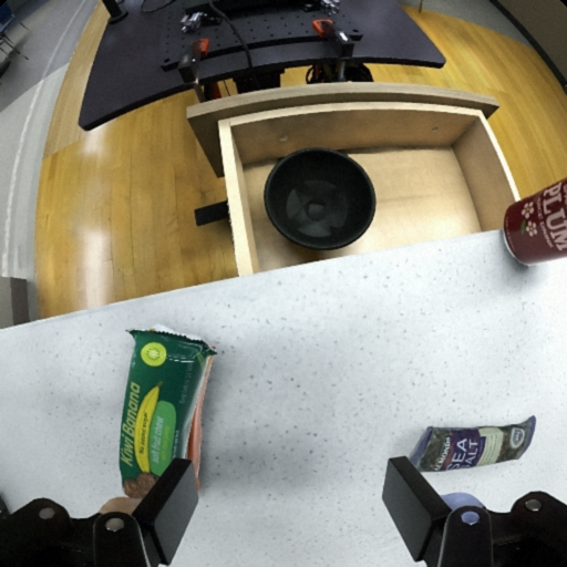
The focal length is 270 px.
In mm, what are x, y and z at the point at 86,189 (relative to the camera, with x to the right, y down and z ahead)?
(-1006, -479, 1087)

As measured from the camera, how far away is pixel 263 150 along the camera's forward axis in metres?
0.324

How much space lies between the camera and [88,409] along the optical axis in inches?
6.80

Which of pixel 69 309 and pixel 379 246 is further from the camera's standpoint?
pixel 69 309

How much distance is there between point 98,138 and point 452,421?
5.748ft

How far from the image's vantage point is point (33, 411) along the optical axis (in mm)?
171

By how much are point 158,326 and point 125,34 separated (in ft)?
1.810

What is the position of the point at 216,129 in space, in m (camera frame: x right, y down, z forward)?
(-0.078, -0.180, 0.277)

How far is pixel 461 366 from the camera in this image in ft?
0.570

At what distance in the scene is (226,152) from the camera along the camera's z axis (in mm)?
258

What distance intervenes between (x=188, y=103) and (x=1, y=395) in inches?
55.89

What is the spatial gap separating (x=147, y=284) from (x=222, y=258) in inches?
13.35

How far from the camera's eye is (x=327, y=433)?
0.171 metres

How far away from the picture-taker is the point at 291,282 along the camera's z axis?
18.1 cm

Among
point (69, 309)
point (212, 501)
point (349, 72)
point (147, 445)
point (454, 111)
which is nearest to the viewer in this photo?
point (147, 445)

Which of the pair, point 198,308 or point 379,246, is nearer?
point 198,308

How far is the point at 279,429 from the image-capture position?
172 millimetres
